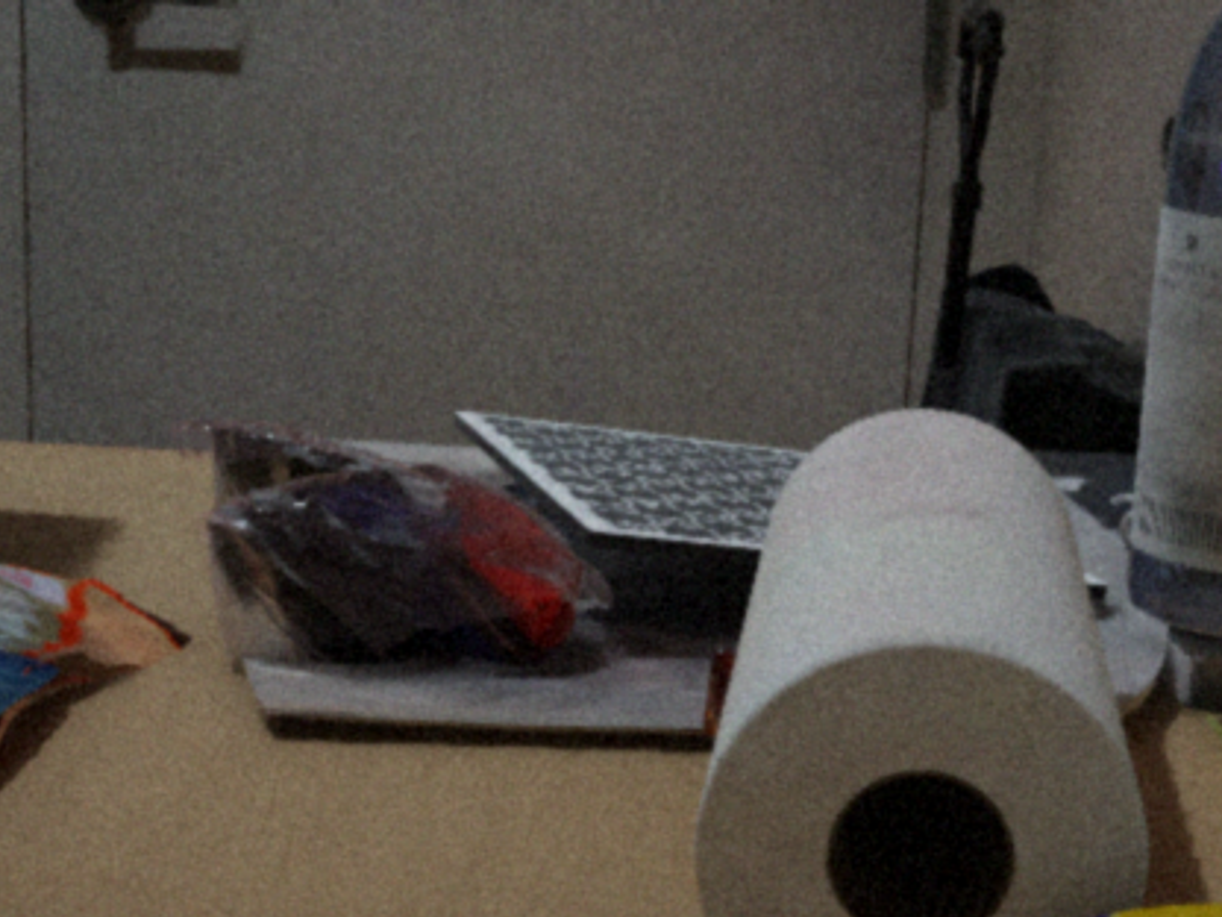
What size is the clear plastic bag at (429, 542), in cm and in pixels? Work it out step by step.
Real span ~ 12.8 cm
Edge pixels: (194, 539), (569, 545)
Span in pixels = sqrt((569 - 194)**2 + (545 - 539)**2) = 375 px
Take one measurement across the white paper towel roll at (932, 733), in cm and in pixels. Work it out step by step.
Real span ~ 10.3 cm
Edge pixels: (702, 791), (1113, 688)
Span in pixels = sqrt((1113 - 702)**2 + (791 - 688)**2) = 424 px
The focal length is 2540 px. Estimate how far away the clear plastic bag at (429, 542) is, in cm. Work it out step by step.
Depth = focal length * real span / span in pixels = 2540 * 12.8 / 375 = 86.7 cm
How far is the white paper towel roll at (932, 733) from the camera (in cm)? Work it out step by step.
Depth = focal length * real span / span in pixels = 2540 * 10.3 / 424 = 61.7 cm
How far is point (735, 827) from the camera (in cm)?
58.3
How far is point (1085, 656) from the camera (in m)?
0.63
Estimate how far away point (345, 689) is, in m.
0.83
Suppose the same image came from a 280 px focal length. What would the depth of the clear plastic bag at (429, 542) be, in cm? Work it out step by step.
Depth = focal length * real span / span in pixels = 280 * 12.8 / 375 = 9.6 cm
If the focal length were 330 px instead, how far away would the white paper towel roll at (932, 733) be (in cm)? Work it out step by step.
Depth = focal length * real span / span in pixels = 330 * 10.3 / 424 = 8.0 cm
